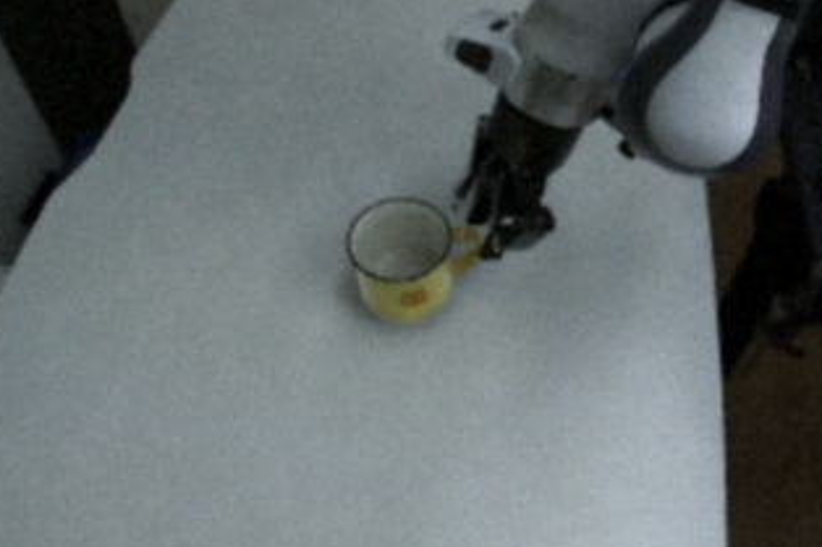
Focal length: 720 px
the yellow cup near [399, 286] grip opening - 10.8 cm
